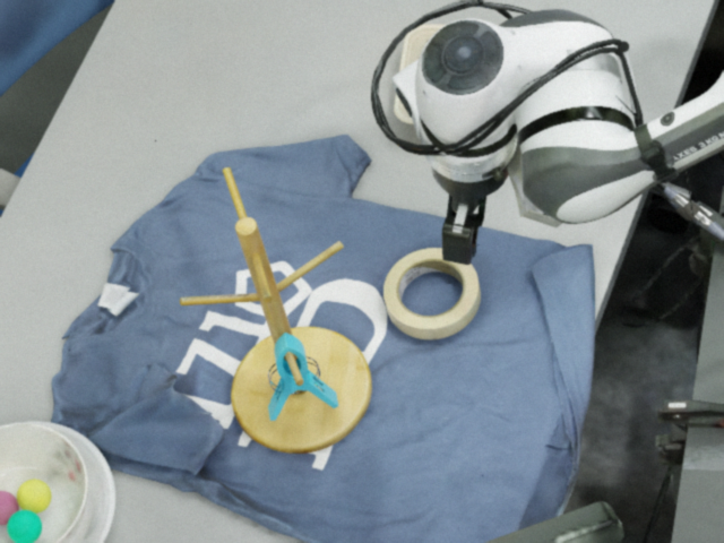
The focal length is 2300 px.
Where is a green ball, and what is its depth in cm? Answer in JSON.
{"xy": [19, 528], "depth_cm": 257.5}
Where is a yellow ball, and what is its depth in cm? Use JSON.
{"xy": [35, 498], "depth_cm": 259.5}
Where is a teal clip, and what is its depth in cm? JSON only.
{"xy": [312, 380], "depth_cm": 258.3}
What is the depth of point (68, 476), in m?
2.626
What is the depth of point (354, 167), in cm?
282.9
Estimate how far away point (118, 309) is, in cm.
275.9
